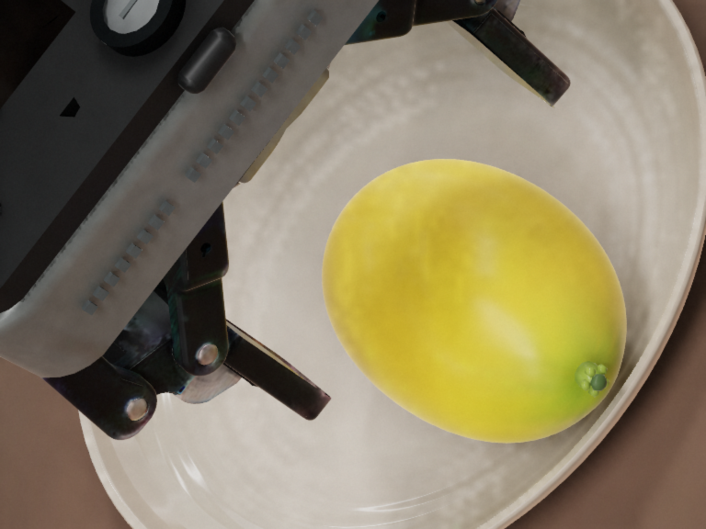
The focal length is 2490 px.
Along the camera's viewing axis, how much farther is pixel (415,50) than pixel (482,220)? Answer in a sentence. Seen from the camera, pixel (415,50) lies further off than pixel (482,220) by about 124 mm.
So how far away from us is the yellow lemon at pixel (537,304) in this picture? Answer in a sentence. Looking through the camera, the yellow lemon at pixel (537,304) is about 572 mm away.
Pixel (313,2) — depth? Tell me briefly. The distance between the lens and pixel (313,2) is 412 mm.
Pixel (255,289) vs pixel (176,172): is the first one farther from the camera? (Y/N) Y
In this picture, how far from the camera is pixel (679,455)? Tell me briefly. The photo places pixel (679,455) at a depth of 604 mm.
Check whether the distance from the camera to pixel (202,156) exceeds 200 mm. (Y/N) Y
